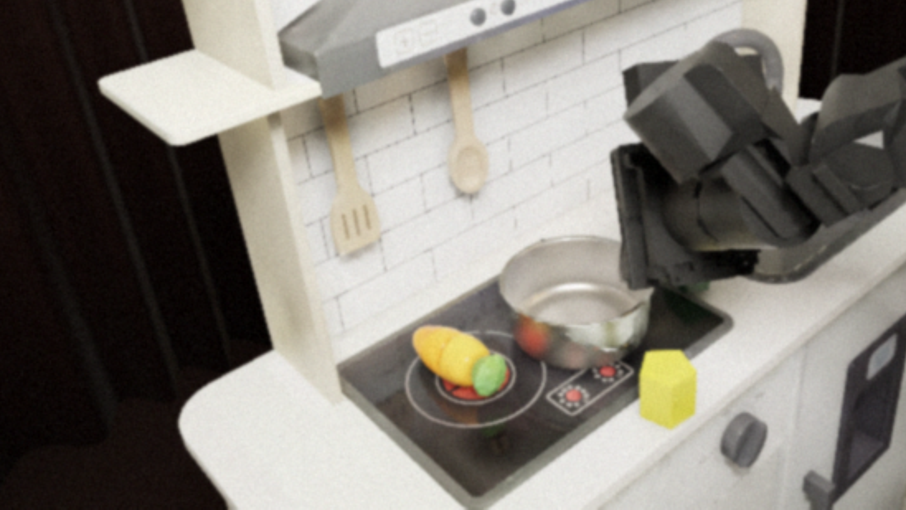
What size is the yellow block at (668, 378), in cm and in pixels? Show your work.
Physical span ~ 5.4 cm
Edge pixels: (668, 350), (668, 429)
Apparent span = 429 - 350 = 79 px
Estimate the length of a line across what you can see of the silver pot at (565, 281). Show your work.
Physical span ~ 10.8 cm
Edge pixels: (507, 302), (649, 302)
Apparent span = 649 - 507 = 142 px
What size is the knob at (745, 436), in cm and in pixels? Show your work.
Physical span ~ 3.9 cm
Edge pixels: (731, 461), (757, 417)
Apparent span = sqrt((757 - 731)**2 + (461 - 417)**2) = 51 px
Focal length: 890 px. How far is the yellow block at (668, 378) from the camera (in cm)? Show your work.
Depth = focal length * physical span / apparent span = 890 * 5.4 / 79 = 60.8 cm
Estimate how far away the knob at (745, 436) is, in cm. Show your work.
Depth = focal length * physical span / apparent span = 890 * 3.9 / 51 = 68.1 cm
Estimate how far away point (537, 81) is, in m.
0.80
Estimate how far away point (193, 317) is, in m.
1.51
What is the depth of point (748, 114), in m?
0.49
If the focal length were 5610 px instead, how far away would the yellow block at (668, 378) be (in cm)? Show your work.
Depth = focal length * physical span / apparent span = 5610 * 5.4 / 79 = 383.5 cm
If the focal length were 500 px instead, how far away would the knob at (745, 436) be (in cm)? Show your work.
Depth = focal length * physical span / apparent span = 500 * 3.9 / 51 = 38.2 cm
